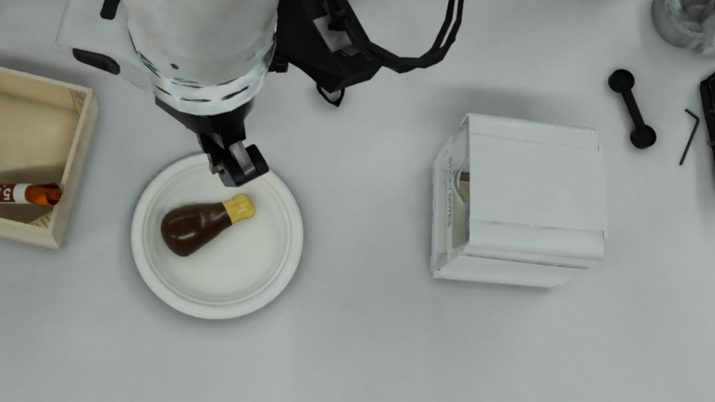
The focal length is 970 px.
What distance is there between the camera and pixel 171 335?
2.771 ft

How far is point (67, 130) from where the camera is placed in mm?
875

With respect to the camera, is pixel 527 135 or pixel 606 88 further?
pixel 606 88

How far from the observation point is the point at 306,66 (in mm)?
626

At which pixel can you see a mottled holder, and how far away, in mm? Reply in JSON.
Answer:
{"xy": [700, 21], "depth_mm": 997}

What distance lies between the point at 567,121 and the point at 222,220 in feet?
1.181

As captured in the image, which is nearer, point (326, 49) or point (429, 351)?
point (326, 49)

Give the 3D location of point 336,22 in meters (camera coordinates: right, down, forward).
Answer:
(-0.014, -0.115, 0.619)

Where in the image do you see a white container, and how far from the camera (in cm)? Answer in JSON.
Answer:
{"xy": [526, 162], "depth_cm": 79.2}

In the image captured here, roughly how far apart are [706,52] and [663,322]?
0.950ft

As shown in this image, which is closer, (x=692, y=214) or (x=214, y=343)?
(x=214, y=343)

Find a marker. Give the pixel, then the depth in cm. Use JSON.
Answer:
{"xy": [10, 189], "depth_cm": 79.7}

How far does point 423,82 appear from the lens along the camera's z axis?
951 millimetres

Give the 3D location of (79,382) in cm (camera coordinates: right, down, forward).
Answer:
(-23.5, 15.4, 82.2)

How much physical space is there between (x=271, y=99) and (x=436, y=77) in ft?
0.543

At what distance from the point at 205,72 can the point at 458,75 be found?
45.3 cm

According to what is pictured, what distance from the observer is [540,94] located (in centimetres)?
96.9

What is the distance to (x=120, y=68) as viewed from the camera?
59.2cm

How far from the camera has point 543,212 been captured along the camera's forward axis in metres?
0.782

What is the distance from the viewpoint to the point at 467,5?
0.983m
